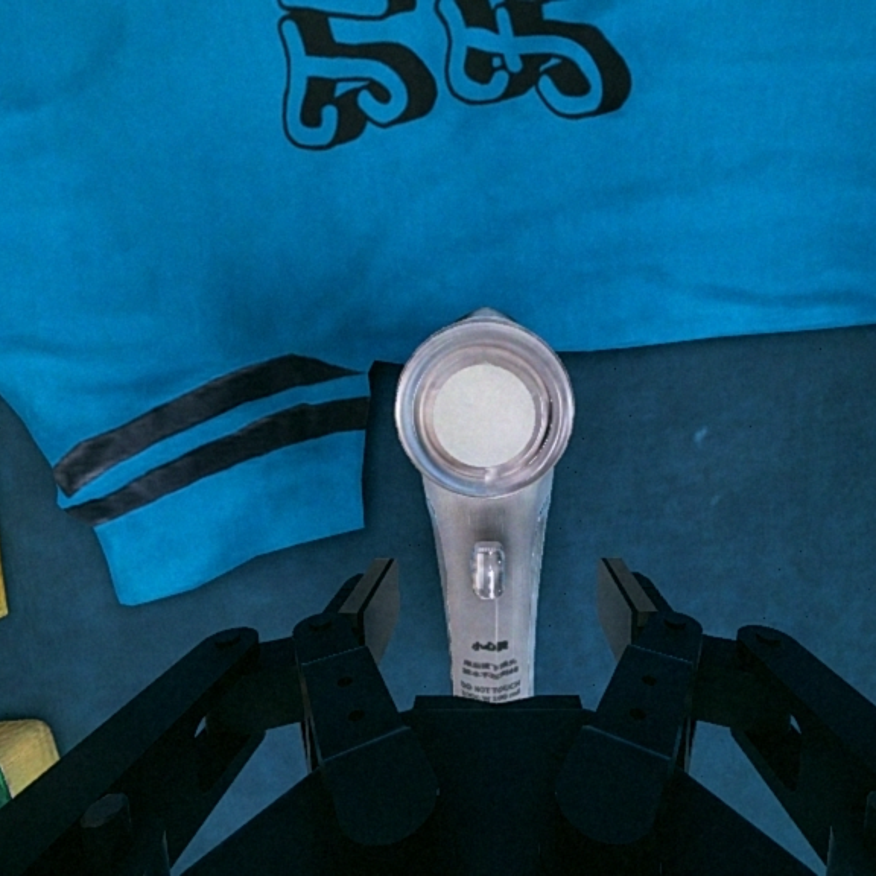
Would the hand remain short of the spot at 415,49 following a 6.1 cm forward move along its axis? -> yep
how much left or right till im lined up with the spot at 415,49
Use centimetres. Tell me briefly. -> 3.9 cm to the left, more or less.
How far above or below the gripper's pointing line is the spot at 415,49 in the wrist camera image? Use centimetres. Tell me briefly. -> Jog 22.2 cm up.
